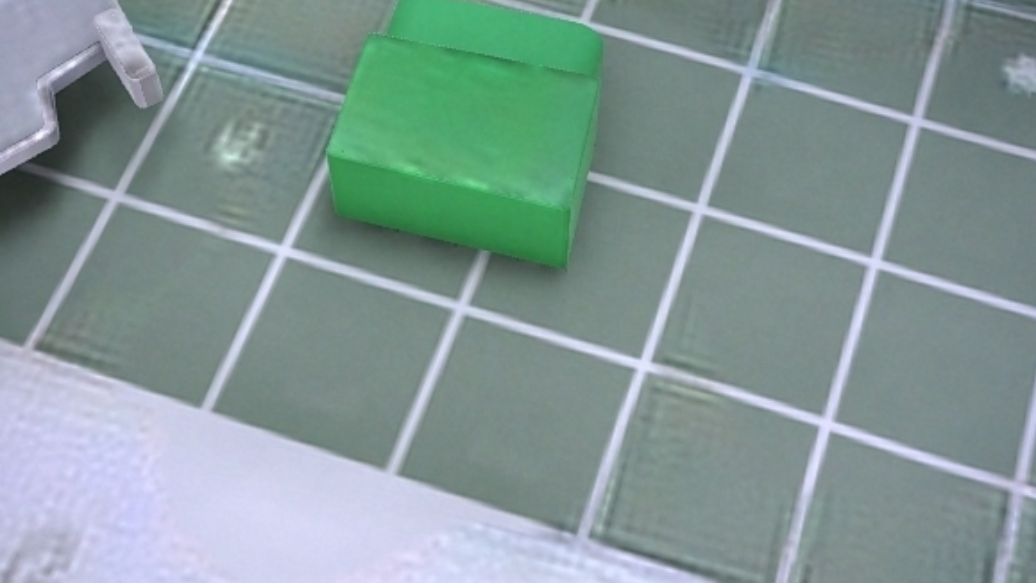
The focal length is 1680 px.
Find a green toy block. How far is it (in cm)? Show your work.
Pixel: (514, 145)
Opposite edges: (347, 93), (593, 151)
Size in the image = √((593 − 347)² + (151 − 93)²) = 253 px
Physical size ≈ 6.4 cm
Depth = focal length × physical size ÷ size in the image = 1680 × 6.4 ÷ 253 = 42.5 cm
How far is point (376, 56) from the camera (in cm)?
42.9
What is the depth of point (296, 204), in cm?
44.0
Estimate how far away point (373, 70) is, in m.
0.427
